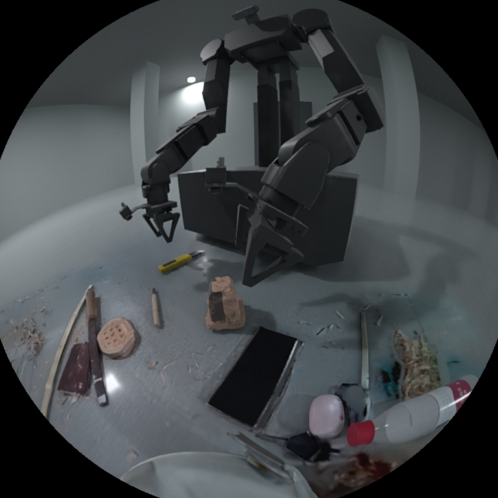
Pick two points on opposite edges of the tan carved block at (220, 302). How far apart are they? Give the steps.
Physical span ≈ 7.1 cm
Edges: (206, 304), (243, 301)
Apparent span = √((243 − 206)² + (304 − 301)²) = 37 px
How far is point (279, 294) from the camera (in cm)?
39.4
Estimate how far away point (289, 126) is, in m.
0.530
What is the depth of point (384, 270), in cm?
44.8
